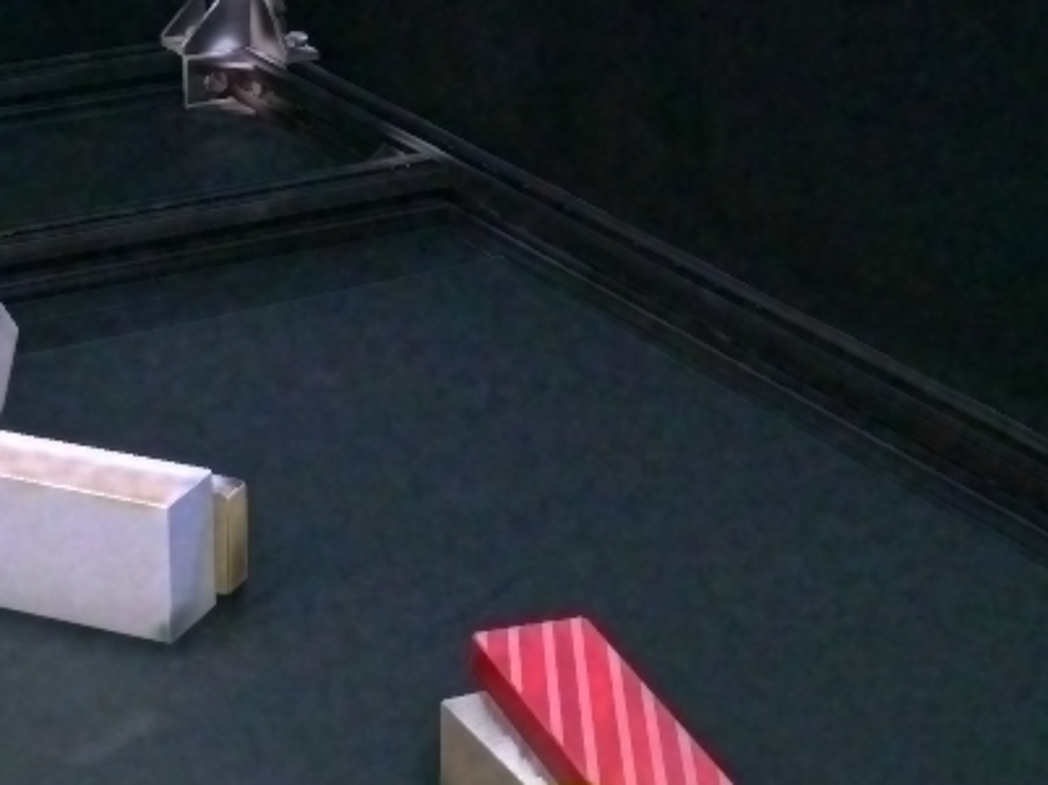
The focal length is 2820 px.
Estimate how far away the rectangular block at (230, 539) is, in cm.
67.5
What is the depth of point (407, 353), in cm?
82.7
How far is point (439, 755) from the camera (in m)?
0.611
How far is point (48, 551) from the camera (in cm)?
66.5
